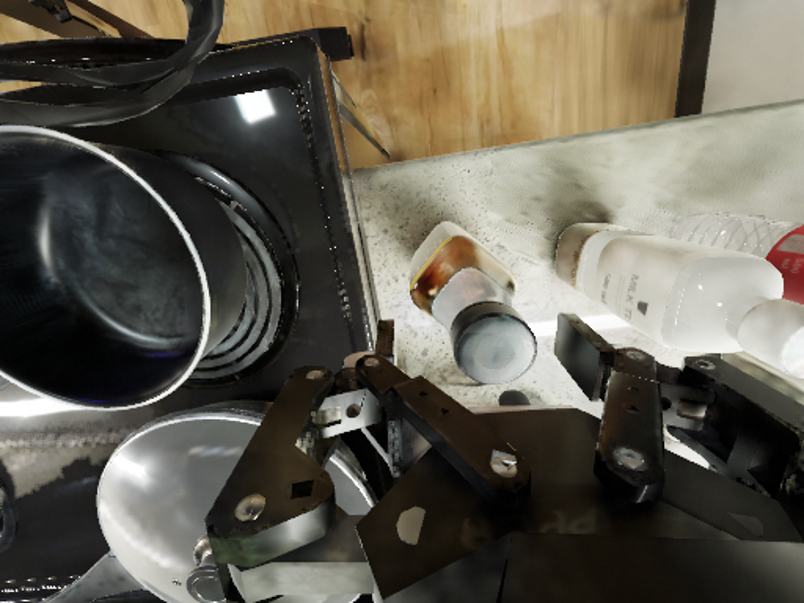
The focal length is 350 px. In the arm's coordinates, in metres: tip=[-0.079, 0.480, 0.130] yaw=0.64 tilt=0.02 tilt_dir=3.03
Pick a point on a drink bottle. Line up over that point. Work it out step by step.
Drink bottle: pixel (649, 269)
Spot straight below the gripper: (458, 295)
Offset right in the picture ~ 0.123 m
Offset up in the picture ~ 0.011 m
Picture right, in the arm's axes = (cos(yaw), sin(yaw)) = (cos(0.64), sin(0.64)) = (0.802, 0.597)
Picture up, in the arm's axes = (-sin(yaw), cos(yaw)) = (-0.597, 0.802)
Move = offset right * picture right + offset up * picture up = 0.123 * (0.802, 0.597) + 0.011 * (-0.597, 0.802) = (0.092, 0.082) m
New position = tip + move = (-0.079, 0.480) + (0.092, 0.082) = (0.013, 0.562) m
Length of the move = sqrt(0.092**2 + 0.082**2) = 0.123 m
Lined up to begin with (within 0.02 m)? 0.123 >= 0.02, so no
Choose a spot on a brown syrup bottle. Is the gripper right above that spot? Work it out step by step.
Brown syrup bottle: pixel (437, 280)
Spot straight below the gripper: (458, 295)
Offset right in the picture ~ -0.012 m
Offset up in the picture ~ 0.007 m
Picture right, in the arm's axes = (cos(yaw), sin(yaw)) = (cos(0.64), sin(0.64)) = (0.802, 0.597)
Picture up, in the arm's axes = (-sin(yaw), cos(yaw)) = (-0.597, 0.802)
Move = offset right * picture right + offset up * picture up = -0.012 * (0.802, 0.597) + 0.007 * (-0.597, 0.802) = (-0.014, -0.002) m
New position = tip + move = (-0.079, 0.480) + (-0.014, -0.002) = (-0.093, 0.478) m
Length of the move = sqrt((-0.014)**2 + (-0.002)**2) = 0.014 m
Lined up (within 0.02 m)? 0.014 < 0.02, so yes
